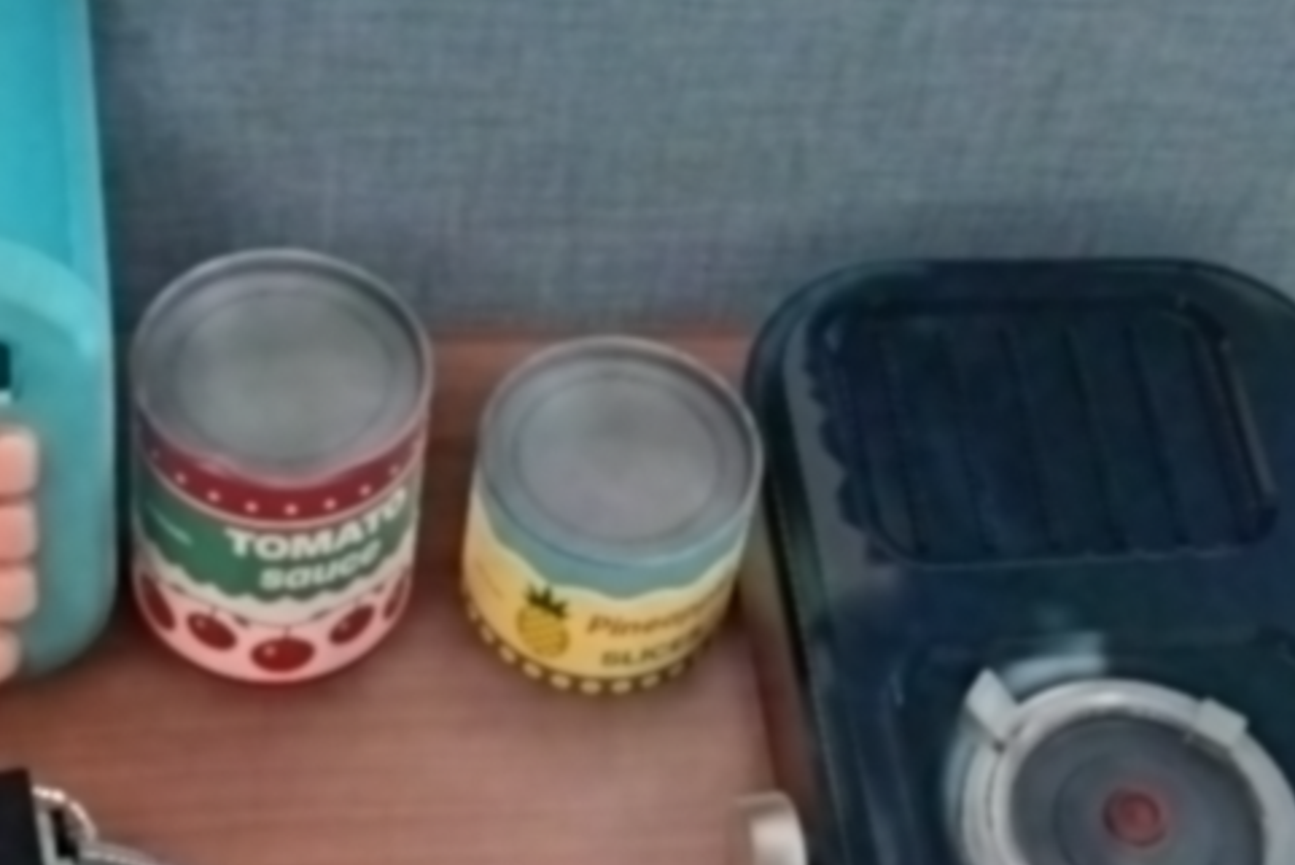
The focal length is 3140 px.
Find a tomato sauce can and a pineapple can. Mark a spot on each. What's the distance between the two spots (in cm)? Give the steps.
Tomato sauce can: at (281, 448), depth: about 67.3 cm
Pineapple can: at (634, 491), depth: about 71.5 cm
Difference in the image plane: about 7.3 cm
Depth difference = 71.5 - 67.3 = 4.2 cm
Distance = sqrt(difference in the image plane^2 + depth difference^2) = sqrt(7.3^2 + 4.2^2) = 8.4 cm
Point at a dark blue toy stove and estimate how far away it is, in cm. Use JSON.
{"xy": [1051, 513], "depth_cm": 74.3}
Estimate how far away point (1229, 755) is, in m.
0.70
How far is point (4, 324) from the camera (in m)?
0.61
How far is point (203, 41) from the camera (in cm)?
71.9
